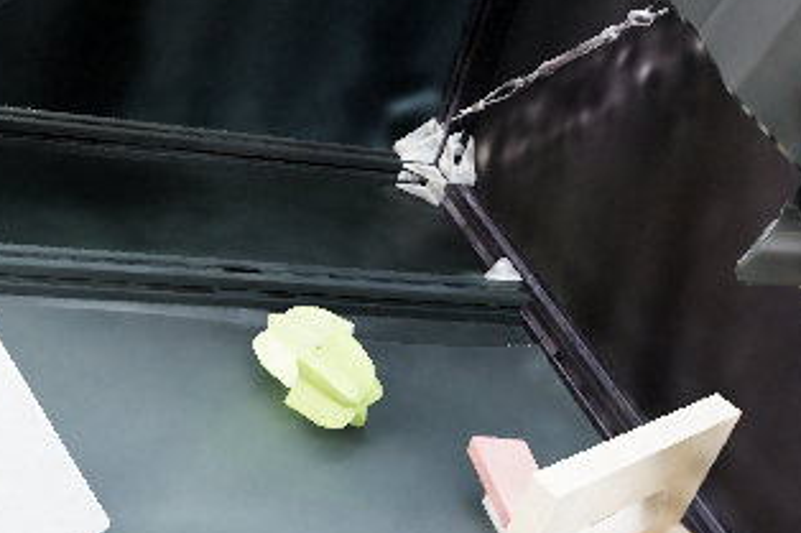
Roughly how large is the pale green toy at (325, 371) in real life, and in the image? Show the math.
True size ≈ 7.2 cm
Opposite edges: (286, 311), (360, 425)
Size in pixels = √((360 - 286)² + (425 - 311)²) = 136 px
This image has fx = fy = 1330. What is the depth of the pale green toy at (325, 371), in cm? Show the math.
Distance = focal length × true size / size in pixels = 1330 × 7.2 / 136 = 70.4 cm
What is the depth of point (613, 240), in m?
0.785
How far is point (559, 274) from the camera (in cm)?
84.2
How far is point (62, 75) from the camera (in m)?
0.885
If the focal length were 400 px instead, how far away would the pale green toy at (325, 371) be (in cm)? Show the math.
Distance = focal length × true size / size in pixels = 400 × 7.2 / 136 = 21.2 cm
